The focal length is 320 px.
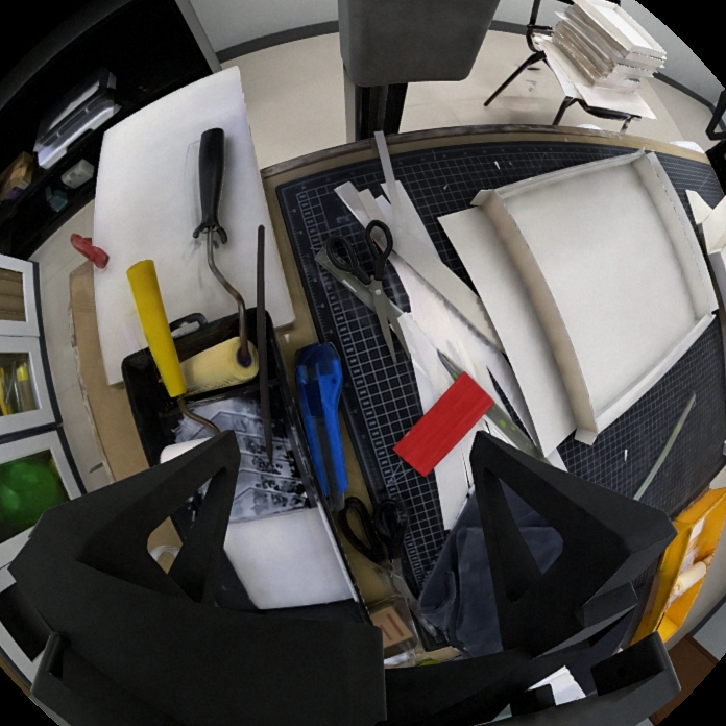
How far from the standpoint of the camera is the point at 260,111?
1057 mm

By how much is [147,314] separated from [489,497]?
0.26 m

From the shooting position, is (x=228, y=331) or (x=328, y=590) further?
(x=328, y=590)

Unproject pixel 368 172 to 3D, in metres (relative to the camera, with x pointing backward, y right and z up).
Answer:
(-0.284, 0.006, 0.192)

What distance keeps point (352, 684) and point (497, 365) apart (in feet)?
0.98

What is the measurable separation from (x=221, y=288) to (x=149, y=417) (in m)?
0.14

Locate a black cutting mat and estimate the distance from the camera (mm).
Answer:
(368, 394), 289 mm

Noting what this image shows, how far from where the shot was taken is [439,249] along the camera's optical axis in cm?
28.7

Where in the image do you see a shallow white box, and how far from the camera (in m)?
(602, 241), 0.288 m

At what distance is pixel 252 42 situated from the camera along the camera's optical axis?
970 mm

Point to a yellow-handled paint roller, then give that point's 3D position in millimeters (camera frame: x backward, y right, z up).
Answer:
(159, 348), at (-215, -160, 12)

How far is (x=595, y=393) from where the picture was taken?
0.958 feet

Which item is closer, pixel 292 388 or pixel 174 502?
pixel 174 502

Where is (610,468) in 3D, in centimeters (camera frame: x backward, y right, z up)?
(-29.8, 30.9, -12.9)

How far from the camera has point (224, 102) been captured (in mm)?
272

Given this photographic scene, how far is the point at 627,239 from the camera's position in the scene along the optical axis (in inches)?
11.38

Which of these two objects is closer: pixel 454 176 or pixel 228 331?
pixel 228 331

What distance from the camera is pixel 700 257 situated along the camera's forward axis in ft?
0.89

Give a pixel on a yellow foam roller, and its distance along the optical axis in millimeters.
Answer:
(201,377), 231 millimeters

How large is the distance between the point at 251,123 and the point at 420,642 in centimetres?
169.3

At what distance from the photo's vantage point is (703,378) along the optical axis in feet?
0.98

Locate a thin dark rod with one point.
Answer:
(262, 337)
